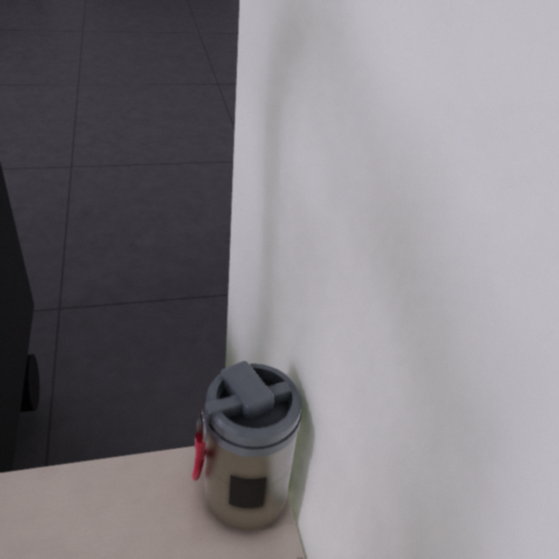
Calculate the distance from the spot at (249, 534) to the flask located at (232, 443). Use a full sentence. The 3D distance between the spot at (249, 534) and the flask located at (232, 443) comes to 129 millimetres.
Report the point-to-point distance between the spot at (79, 548) and the spot at (40, 555). Use a full sentence. Going straight from the spot at (79, 548) to the spot at (40, 555) covers 32 millimetres.
Let me know the depth of the flask located at (232, 443). Tell me briefly. The depth of the flask located at (232, 443) is 457 millimetres.
How much extra distance from the camera does the spot at (180, 457) have compared with the spot at (279, 483)? Use a full sentence. The depth gap between the spot at (279, 483) and the farther spot at (180, 457) is 85 millimetres.
How far is the spot at (157, 473) from me, looking through this camera? Tell me briefly. The depth of the spot at (157, 473) is 574 millimetres.
I want to know how far the spot at (40, 555) is from the camera. Tell me briefly. The spot at (40, 555) is at a depth of 505 millimetres.
Find the distance between the spot at (279, 483) and the spot at (113, 521). Use a full sentence. From the spot at (279, 483) to the spot at (113, 521) it is 158 millimetres.
